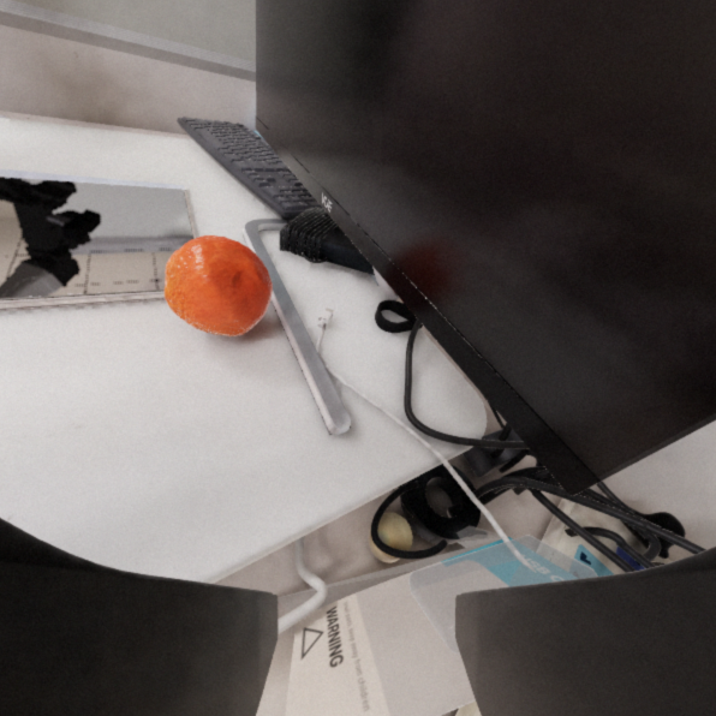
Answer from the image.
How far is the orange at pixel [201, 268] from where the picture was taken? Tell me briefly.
It's 0.198 m away.
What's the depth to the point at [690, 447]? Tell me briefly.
Roughly 0.225 m from the viewpoint.
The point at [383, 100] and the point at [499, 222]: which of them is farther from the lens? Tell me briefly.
The point at [383, 100] is the farther one.
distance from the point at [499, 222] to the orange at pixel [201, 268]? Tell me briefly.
I get 0.178 m.
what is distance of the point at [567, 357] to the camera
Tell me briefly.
0.114 m, roughly.
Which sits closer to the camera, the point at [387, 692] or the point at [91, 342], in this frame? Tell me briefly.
The point at [387, 692], by the look of it.
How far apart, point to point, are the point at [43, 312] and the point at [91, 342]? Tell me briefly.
About 0.052 m.
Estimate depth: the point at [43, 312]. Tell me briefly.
Roughly 0.232 m from the viewpoint.
